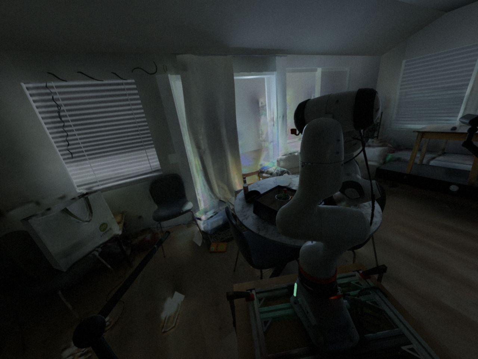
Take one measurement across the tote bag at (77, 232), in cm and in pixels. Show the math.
Physical size ≈ 48.1 cm
Edges: (58, 203), (91, 252)
Size in pixels = sqrt((91 - 58)^2 + (252 - 203)^2) = 59 px
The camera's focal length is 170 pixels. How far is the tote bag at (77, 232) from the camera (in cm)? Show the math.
Depth = focal length * physical size / size in pixels = 170 * 48.1 / 59 = 138.6 cm
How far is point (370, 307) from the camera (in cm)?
61.7
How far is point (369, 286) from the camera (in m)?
0.667
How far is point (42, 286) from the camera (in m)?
1.236
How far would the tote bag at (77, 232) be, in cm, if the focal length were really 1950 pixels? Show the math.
Depth = focal length * physical size / size in pixels = 1950 * 48.1 / 59 = 1589.7 cm
